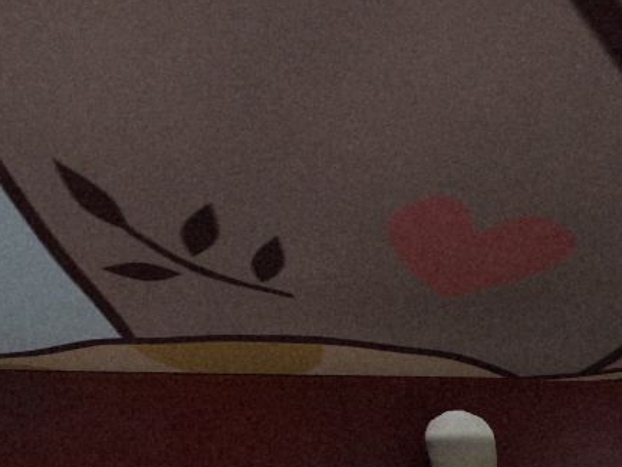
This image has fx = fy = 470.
For this image, determine the depth of the spot at pixel 480,421.
a) 12 centimetres
b) 18 centimetres
c) 8 centimetres
Answer:
b) 18 centimetres
What's the range from the camera to the spot at pixel 479,421?
a) 11 centimetres
b) 18 centimetres
Answer:
b) 18 centimetres
What's the depth to the spot at pixel 483,440?
a) 7 centimetres
b) 11 centimetres
c) 18 centimetres
d) 5 centimetres
Answer:
c) 18 centimetres
